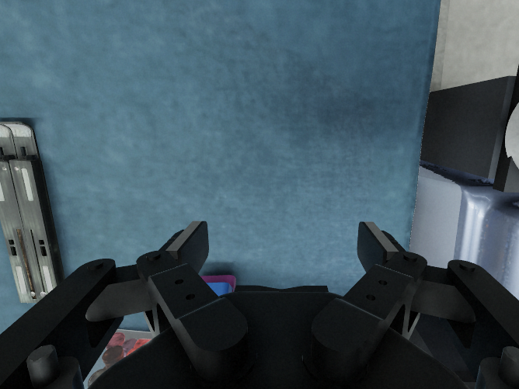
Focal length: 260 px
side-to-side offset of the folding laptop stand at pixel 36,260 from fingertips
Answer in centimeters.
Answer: left: 36.6
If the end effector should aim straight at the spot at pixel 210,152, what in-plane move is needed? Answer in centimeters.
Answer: left: 10.5 and up: 2.1
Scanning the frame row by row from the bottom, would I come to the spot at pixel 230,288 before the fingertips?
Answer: yes
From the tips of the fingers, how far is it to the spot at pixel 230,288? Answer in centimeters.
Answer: 25.9
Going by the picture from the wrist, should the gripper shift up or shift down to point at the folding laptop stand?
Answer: down
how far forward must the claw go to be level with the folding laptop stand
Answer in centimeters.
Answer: 20.4
